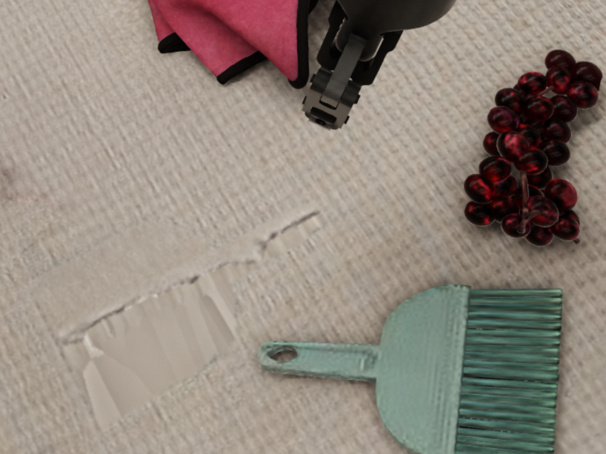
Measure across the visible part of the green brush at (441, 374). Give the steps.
Real size: about 18.3 cm
Edge pixels: (260, 366), (558, 380)
Size in pixels = sqrt((558 - 260)^2 + (380 - 366)^2) = 298 px
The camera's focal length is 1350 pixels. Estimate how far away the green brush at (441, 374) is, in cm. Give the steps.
Distance from the camera = focal length * real size / size in pixels = 1350 * 18.3 / 298 = 82.9 cm
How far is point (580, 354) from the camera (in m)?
0.82
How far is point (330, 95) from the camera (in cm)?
69.6
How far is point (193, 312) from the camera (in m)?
0.89
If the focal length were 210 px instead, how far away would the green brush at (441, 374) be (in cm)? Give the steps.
Distance from the camera = focal length * real size / size in pixels = 210 * 18.3 / 298 = 12.9 cm
